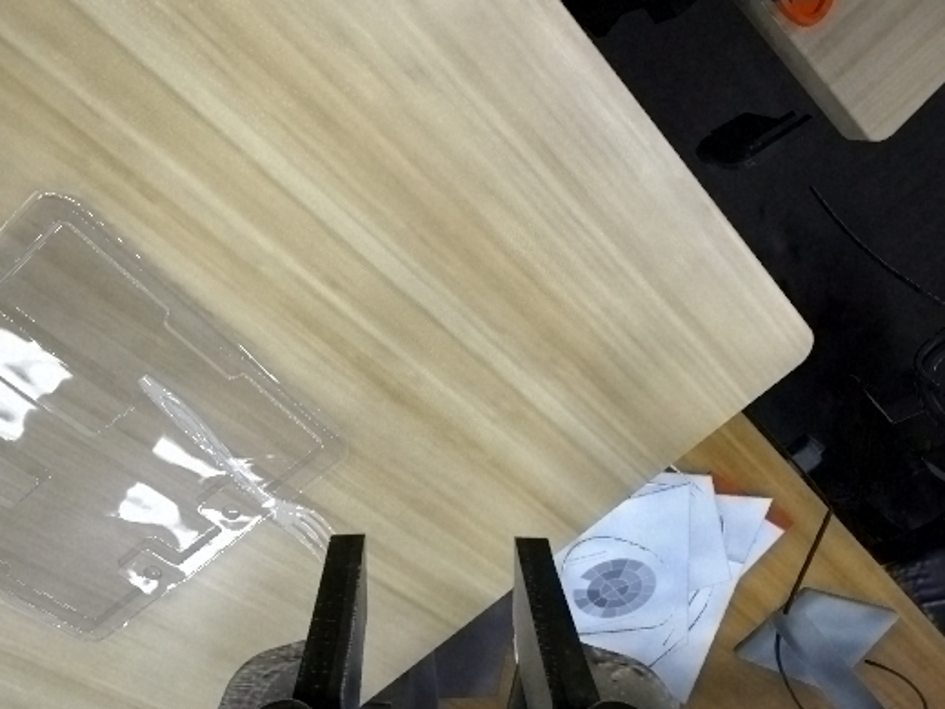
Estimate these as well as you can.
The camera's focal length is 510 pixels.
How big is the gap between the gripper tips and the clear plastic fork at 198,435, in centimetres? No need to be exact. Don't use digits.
twenty-five centimetres
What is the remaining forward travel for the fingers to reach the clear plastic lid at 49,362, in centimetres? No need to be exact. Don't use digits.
eighteen centimetres
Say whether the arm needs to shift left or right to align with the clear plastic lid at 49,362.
left
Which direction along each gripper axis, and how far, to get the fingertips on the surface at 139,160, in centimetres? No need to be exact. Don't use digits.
left: fifteen centimetres; up: ten centimetres; forward: eighteen centimetres
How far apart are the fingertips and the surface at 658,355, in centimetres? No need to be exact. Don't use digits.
twenty-eight centimetres
